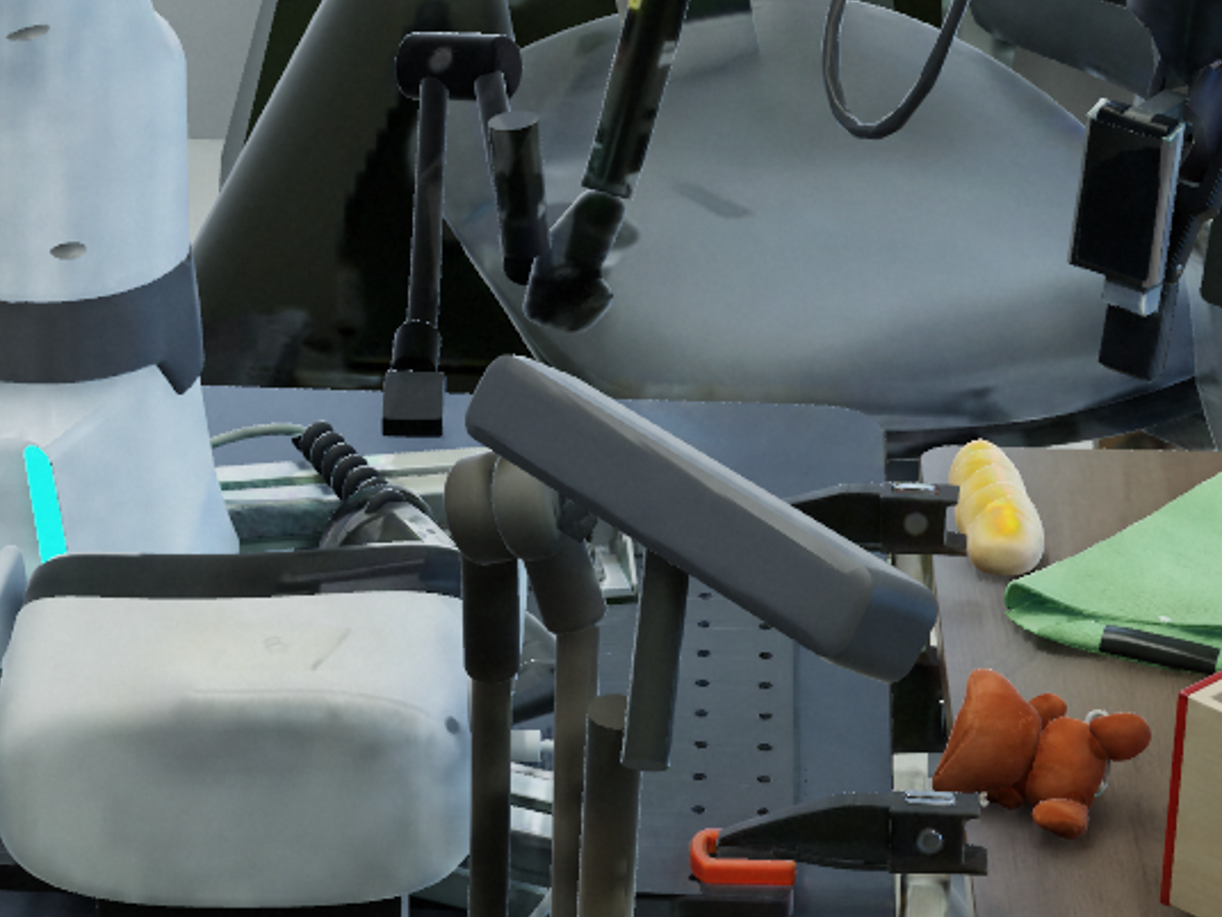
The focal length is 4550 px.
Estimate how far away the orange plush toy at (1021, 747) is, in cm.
178.2
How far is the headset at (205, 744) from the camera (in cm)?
161.1
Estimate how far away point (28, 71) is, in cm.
167.5
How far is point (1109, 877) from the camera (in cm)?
173.6
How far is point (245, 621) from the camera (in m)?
1.581
